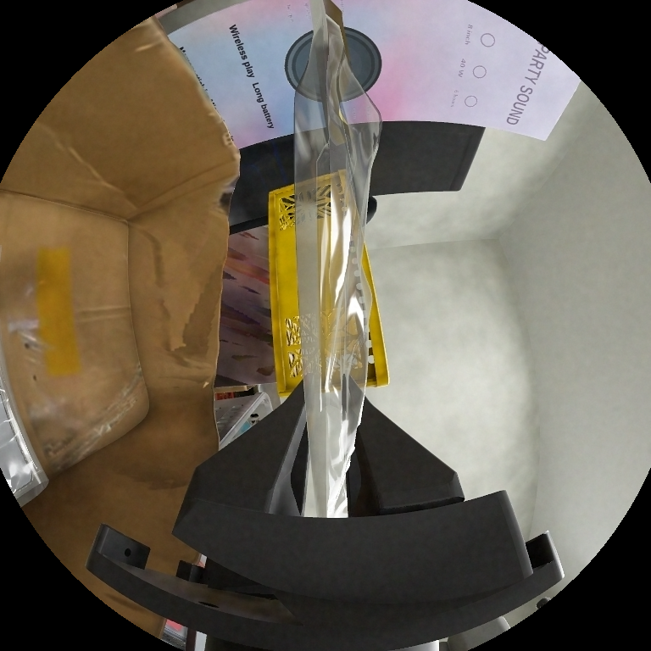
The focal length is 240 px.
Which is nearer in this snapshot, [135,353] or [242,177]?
[135,353]

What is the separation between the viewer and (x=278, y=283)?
30.3cm

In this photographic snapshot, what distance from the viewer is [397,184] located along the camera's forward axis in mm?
516

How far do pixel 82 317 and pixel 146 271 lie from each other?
10.8 centimetres

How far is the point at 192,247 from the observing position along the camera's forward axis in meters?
0.264

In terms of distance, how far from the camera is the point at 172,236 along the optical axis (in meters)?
0.262

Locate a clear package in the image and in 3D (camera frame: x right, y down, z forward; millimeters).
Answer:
[342,131], at (2, -26, 25)

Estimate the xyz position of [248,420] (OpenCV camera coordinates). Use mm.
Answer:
(-144, 177, 420)

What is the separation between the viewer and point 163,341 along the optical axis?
270 millimetres

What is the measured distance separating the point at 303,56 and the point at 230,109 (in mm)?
136

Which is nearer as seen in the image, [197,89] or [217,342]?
[197,89]

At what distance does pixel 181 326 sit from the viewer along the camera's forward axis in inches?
10.71

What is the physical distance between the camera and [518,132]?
10.71 inches

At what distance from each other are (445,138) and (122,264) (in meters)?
0.631

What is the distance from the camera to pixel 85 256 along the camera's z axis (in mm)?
183

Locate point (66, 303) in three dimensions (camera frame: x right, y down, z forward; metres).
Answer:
(-0.281, -0.024, 0.158)

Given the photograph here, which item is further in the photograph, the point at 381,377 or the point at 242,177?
the point at 242,177

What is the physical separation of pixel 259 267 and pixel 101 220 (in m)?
0.251
